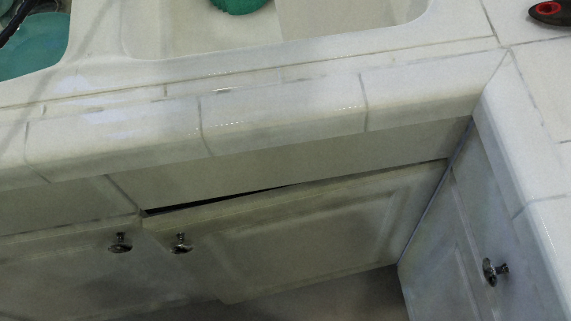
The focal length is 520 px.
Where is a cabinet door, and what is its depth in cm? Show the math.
Location: (251, 249)
Edges: (180, 262), (425, 208)
Span in the image = sqrt((425 - 180)^2 + (262 - 208)^2) = 251 px
Actual span: about 39.9 cm
Depth = focal length * actual span / span in the image = 520 * 39.9 / 251 = 82.7 cm
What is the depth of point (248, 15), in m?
0.802
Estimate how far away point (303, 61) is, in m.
0.518
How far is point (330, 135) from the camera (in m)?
0.529
